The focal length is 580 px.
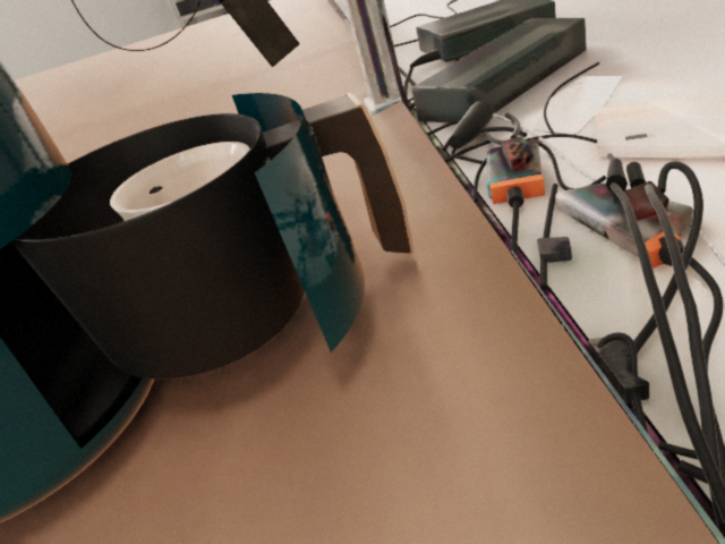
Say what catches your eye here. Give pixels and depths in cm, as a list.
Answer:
- power supply (531, 61): 73.3 cm
- cable connector (561, 248): 43.5 cm
- hub (525, 155): 52.9 cm

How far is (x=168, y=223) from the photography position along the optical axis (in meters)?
0.306

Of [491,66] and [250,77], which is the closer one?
[491,66]

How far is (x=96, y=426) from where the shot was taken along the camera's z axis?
389mm

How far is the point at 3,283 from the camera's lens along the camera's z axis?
0.474 meters

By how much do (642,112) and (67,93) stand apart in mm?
1515

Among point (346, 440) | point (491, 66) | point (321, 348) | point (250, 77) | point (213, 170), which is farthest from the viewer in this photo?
point (250, 77)

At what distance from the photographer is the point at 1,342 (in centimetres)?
30.1

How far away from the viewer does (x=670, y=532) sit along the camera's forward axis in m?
0.241

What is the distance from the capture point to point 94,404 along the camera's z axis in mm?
367

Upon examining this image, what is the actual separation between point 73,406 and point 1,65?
21.0 centimetres

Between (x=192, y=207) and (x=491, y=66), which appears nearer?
(x=192, y=207)

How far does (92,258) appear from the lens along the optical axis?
1.010 feet

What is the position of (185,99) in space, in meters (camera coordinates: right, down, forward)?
(-0.352, -0.343, 1.159)

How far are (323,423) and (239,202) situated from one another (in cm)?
13.9

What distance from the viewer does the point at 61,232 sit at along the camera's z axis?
1.347 feet

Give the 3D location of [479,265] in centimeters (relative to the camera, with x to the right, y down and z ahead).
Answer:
(8.7, -0.5, 43.2)

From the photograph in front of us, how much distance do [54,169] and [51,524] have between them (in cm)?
20.8
